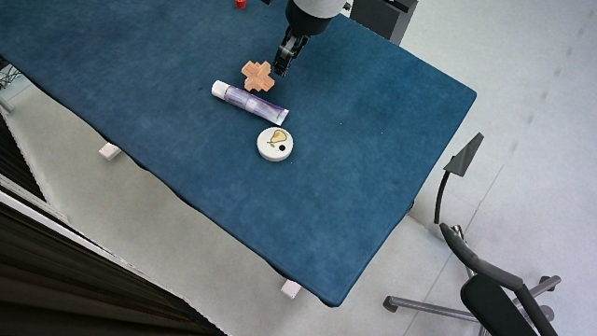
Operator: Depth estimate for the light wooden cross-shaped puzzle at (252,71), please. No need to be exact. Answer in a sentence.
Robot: I'd estimate 75 cm.
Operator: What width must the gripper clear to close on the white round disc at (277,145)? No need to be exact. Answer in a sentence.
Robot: That'd be about 7 cm.
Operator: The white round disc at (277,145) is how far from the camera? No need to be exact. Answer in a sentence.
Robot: The depth is 71 cm.
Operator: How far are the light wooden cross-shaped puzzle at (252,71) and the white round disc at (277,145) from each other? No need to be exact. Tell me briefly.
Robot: Around 17 cm.
